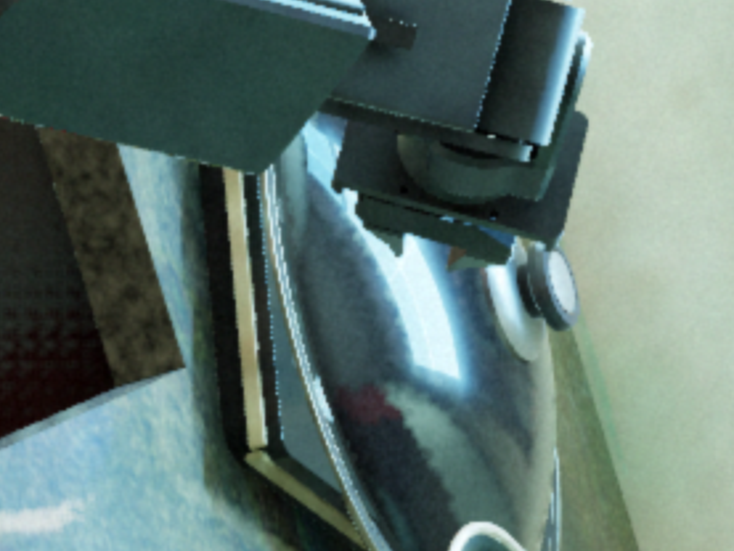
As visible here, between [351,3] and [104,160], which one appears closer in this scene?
[351,3]

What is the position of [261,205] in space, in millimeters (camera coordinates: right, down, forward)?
(-51, -34, 2264)

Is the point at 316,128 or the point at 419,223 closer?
the point at 419,223

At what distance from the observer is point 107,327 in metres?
2.23

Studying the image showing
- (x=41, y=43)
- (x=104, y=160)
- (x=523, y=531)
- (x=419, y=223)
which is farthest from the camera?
(x=523, y=531)

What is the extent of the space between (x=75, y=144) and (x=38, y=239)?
6.6 cm

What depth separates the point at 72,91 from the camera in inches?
67.11

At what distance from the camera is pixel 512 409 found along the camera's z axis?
2.38m

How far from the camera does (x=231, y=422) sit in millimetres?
2237

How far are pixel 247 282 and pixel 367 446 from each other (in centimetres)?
10.6

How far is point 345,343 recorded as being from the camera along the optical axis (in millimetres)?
2283

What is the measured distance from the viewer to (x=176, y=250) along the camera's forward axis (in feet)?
7.37

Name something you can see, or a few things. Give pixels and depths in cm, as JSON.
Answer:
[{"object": "black induction cooker", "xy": [258, 385], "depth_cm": 222.2}]

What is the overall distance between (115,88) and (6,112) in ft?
0.14

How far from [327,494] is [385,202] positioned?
282mm

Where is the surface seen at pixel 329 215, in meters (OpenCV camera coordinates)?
(-0.018, -0.029, 2.301)

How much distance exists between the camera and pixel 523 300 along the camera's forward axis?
93.92 inches

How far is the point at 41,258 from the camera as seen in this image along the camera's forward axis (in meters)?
2.27
